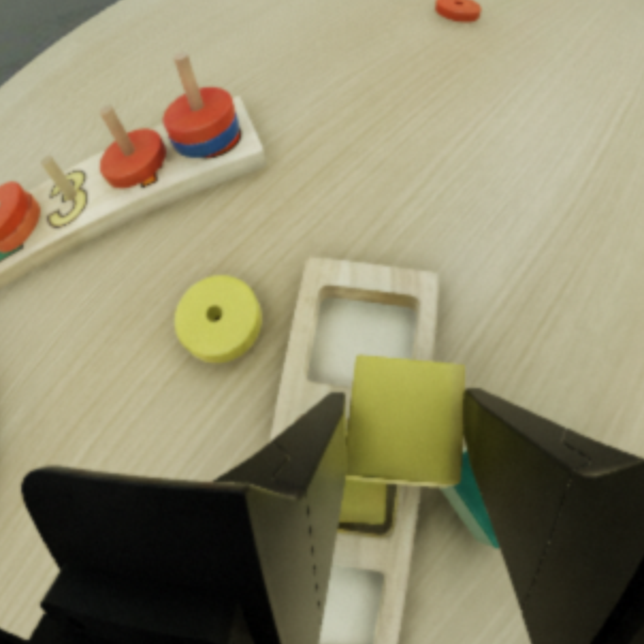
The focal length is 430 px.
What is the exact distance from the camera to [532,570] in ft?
0.208

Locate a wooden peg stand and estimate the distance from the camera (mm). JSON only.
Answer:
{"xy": [84, 207], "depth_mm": 197}

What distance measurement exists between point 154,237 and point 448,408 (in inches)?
6.45

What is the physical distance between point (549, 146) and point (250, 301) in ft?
0.618

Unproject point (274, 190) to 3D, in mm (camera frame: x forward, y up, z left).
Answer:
(205, 65, 24)

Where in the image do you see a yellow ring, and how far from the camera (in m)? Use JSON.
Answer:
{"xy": [218, 348], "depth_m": 0.163}

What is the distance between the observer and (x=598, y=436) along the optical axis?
0.479 ft

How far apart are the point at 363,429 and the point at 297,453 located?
37mm

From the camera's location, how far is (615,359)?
158mm

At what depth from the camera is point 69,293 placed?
19.2 centimetres

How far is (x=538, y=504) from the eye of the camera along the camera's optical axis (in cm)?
6.3

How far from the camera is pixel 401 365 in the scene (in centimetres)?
10.9

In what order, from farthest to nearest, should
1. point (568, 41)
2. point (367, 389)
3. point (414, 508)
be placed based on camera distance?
point (568, 41) → point (414, 508) → point (367, 389)

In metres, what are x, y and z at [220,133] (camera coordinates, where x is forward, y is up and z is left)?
(0.191, 0.092, 0.050)

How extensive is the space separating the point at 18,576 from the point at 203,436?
122 mm

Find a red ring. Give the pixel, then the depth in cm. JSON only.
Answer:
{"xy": [220, 101], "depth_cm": 18.9}

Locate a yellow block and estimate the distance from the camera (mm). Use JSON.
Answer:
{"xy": [406, 444], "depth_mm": 101}

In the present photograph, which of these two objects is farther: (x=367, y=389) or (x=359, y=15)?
(x=359, y=15)

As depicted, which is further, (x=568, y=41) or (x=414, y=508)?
(x=568, y=41)

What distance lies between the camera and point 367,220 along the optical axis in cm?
19.3

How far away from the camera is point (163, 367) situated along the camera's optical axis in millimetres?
173
